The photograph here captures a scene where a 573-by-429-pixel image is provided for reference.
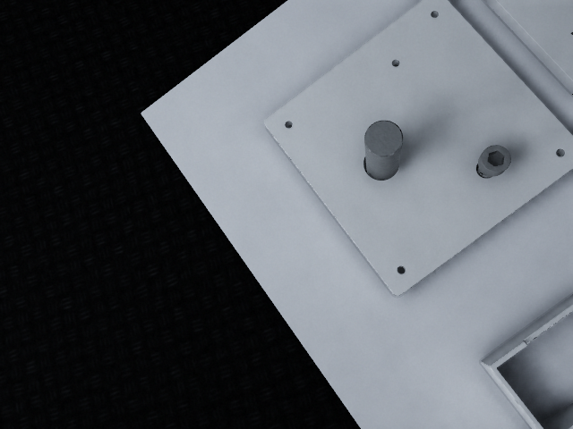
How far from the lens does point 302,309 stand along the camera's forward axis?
0.265 meters

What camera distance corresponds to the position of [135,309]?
0.285 meters

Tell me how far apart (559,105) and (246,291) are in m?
0.177

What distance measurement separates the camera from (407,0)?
280 millimetres

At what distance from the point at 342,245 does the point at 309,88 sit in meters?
0.080

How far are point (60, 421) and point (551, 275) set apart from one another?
0.831 ft

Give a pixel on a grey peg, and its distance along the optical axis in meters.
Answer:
(382, 146), 0.221 meters

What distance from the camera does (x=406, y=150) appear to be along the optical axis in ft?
0.852

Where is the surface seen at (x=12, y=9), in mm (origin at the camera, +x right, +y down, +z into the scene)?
(-164, -123, 326)

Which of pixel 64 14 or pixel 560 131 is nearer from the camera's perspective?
pixel 560 131

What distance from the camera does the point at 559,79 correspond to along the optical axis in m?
0.261

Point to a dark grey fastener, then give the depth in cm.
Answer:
(493,155), 23.8 cm

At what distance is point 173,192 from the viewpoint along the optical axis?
0.956 ft

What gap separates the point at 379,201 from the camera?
0.258 metres

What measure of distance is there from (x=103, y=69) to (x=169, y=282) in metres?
0.129

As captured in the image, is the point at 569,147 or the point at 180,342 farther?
the point at 180,342

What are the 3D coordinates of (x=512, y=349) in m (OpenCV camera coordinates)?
(0.095, 0.057, 0.229)

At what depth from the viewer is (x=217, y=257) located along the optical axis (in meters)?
0.282

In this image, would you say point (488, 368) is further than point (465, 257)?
No
